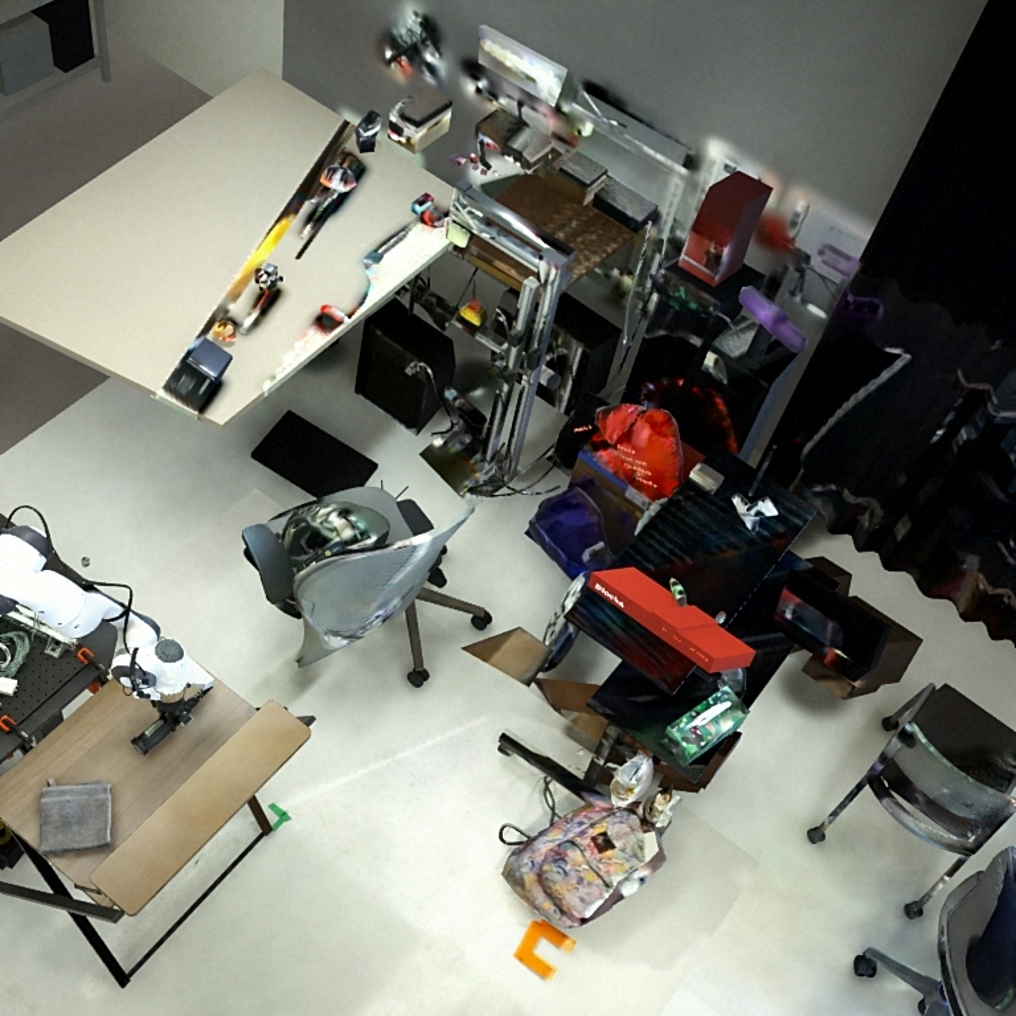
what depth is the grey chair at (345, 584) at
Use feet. 12 feet
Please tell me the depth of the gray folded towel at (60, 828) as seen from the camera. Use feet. 11 feet
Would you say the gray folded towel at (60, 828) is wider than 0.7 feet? No
